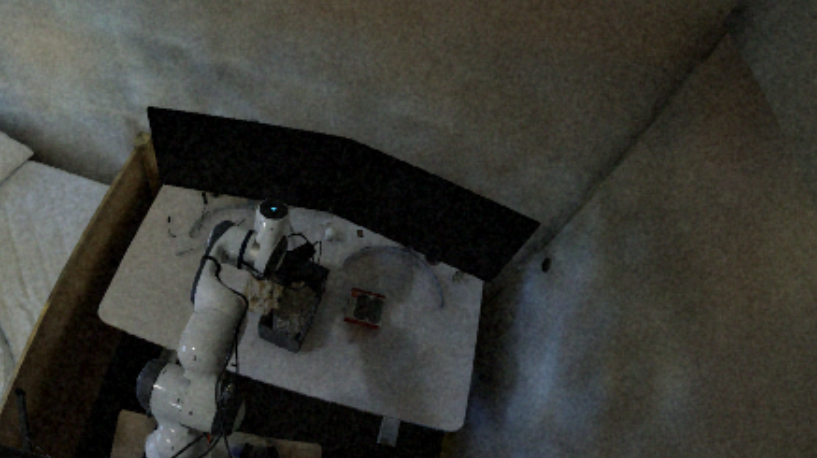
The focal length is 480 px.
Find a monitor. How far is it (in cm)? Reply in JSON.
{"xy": [307, 174], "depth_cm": 151.1}
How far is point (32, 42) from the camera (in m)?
1.486
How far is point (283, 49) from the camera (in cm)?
133.1
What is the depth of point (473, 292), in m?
1.808
